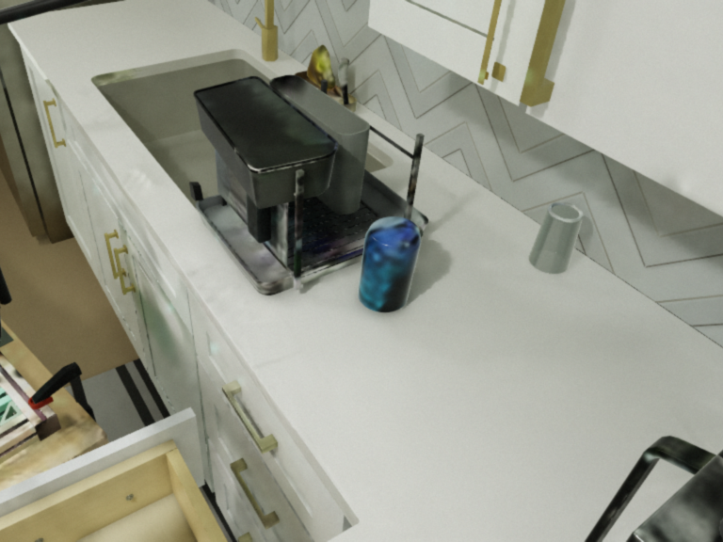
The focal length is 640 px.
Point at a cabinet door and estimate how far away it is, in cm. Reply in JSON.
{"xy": [104, 244], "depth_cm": 189.0}
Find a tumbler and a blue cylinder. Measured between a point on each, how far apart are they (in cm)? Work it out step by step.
Tumbler: at (554, 238), depth ≈ 105.6 cm
Blue cylinder: at (392, 274), depth ≈ 96.1 cm
Offset across the image ≈ 28.9 cm
Depth offset = 105.6 - 96.1 = 9.5 cm
Straight-line distance = sqrt(offset across the image^2 + depth offset^2) = sqrt(28.9^2 + 9.5^2) = 30.4 cm
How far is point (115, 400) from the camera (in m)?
1.999
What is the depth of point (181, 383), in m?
1.538
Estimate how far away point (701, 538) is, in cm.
38.8
